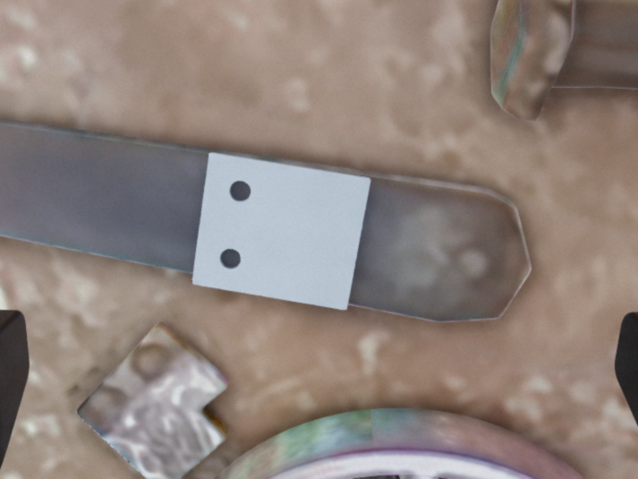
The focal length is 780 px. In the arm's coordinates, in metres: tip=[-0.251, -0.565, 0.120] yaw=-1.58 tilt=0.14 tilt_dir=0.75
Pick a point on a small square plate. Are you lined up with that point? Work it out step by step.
Small square plate: pixel (300, 243)
Going straight down, the gripper lands at: (328, 201)
Gap right in the image ≈ -0.007 m
Gap up in the image ≈ -0.012 m
Image right, in the arm's axes = (cos(yaw), sin(yaw)) = (cos(-1.58), sin(-1.58)) = (-0.009, -1.000)
Image up, in the arm's axes = (-sin(yaw), cos(yaw)) = (1.000, -0.009)
Move = gap right × image right + gap up × image up = -0.007 × (-0.009, -1.000) + (-0.012) × (1.000, -0.009) = (-0.012, 0.007) m
Target = tip + move = (-0.251, -0.565) + (-0.012, 0.007) = (-0.263, -0.558) m
Distance to move = √((-0.012)² + 0.007²) = 0.014 m
Lined up (within 0.02 m)? 0.014 < 0.02, so yes
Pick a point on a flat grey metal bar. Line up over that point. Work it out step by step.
Flat grey metal bar: pixel (62, 186)
Going straight down, the gripper lands at: (328, 201)
Gap right in the image ≈ -0.072 m
Gap up in the image ≈ 0.001 m
Image right, in the arm's axes = (cos(yaw), sin(yaw)) = (cos(-1.58), sin(-1.58)) = (-0.009, -1.000)
Image up, in the arm's axes = (-sin(yaw), cos(yaw)) = (1.000, -0.009)
Move = gap right × image right + gap up × image up = -0.072 × (-0.009, -1.000) + 0.001 × (1.000, -0.009) = (0.002, 0.072) m
Target = tip + move = (-0.251, -0.565) + (0.002, 0.072) = (-0.249, -0.493) m
Distance to move = √(0.002² + 0.072²) = 0.072 m
Lined up before the move (within 0.02 m)? 0.072 ≥ 0.02, so no
